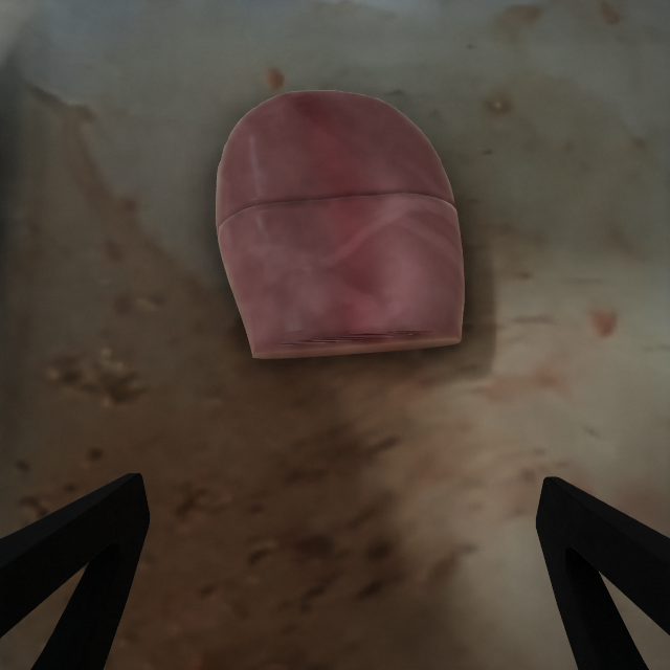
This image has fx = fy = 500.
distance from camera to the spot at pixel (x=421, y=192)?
about 6.5 inches
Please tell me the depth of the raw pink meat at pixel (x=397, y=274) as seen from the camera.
about 6.2 inches
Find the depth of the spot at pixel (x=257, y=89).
about 8.3 inches
